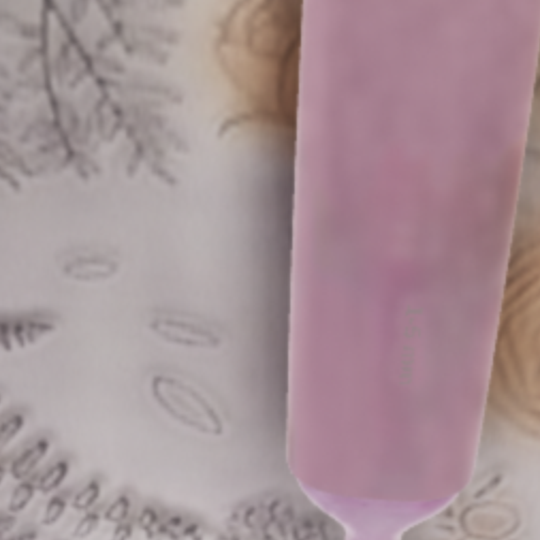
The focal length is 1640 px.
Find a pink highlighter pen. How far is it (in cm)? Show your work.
Position in the image: (413, 321)
Edge pixels: (292, 225), (511, 236)
Span in the image = √((511 - 292)² + (236 - 225)²) = 219 px
Real span ≈ 2.3 cm
Depth = focal length × real span / span in the image = 1640 × 2.3 / 219 = 17.2 cm
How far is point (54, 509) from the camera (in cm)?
23.3
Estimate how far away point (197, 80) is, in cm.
17.5
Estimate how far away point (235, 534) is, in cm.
23.4
